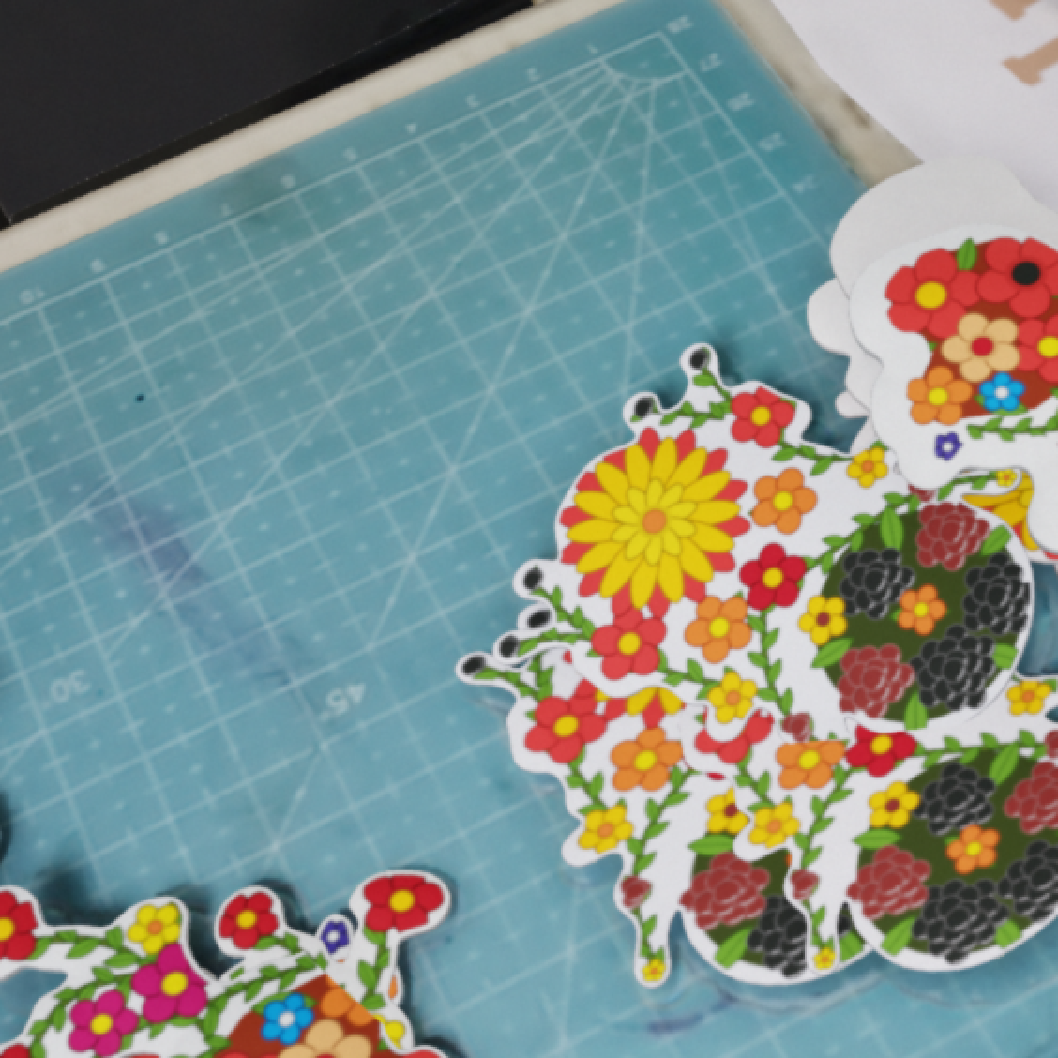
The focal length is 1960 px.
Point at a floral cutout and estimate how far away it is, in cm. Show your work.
Location: (740, 528)
Endpoints: (569, 489), (1014, 669)
Span in the image = √((1014 − 569)² + (669 − 489)²) = 480 px
Actual span ≈ 6.1 cm
Distance from the camera = focal length × actual span ÷ span in the image = 1960 × 6.1 ÷ 480 = 24.9 cm
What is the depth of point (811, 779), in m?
0.224
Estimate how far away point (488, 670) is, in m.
0.237
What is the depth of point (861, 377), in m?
0.251
